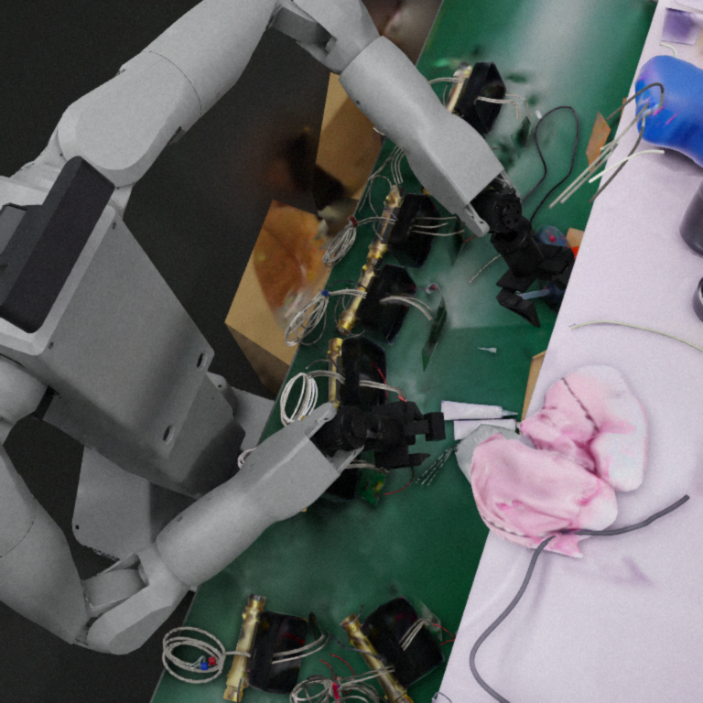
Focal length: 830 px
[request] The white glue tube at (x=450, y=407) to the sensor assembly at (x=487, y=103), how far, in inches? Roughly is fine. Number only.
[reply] 27
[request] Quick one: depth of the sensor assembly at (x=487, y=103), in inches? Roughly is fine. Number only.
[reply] 69
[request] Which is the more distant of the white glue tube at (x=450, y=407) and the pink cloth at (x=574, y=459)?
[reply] white glue tube
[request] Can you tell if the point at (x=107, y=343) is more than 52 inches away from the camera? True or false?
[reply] False.
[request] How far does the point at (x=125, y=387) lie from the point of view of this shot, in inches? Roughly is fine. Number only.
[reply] 41
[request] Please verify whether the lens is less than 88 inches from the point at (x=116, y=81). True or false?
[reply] True.
